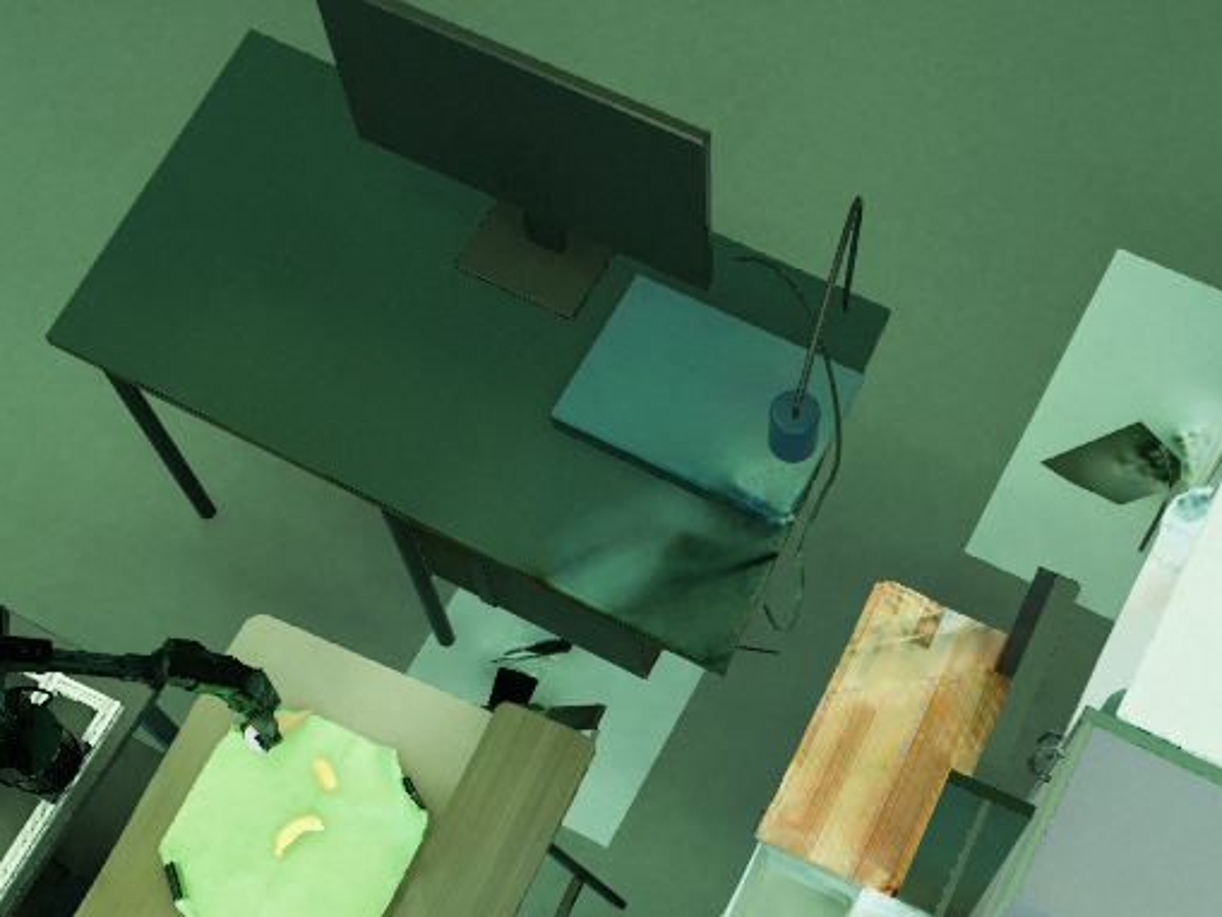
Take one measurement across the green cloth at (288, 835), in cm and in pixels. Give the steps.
True span ~ 28.7 cm
Endpoints: (193, 787), (395, 890)
Apparent span = sqrt((395 - 193)**2 + (890 - 787)**2) = 227 px
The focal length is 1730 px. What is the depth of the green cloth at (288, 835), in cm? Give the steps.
Depth = focal length * true span / apparent span = 1730 * 28.7 / 227 = 218.7 cm
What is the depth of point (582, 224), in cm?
234.5
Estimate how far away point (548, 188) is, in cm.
230.5
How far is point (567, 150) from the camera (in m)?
2.20
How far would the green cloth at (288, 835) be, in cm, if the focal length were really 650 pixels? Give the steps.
Depth = focal length * true span / apparent span = 650 * 28.7 / 227 = 82.2 cm
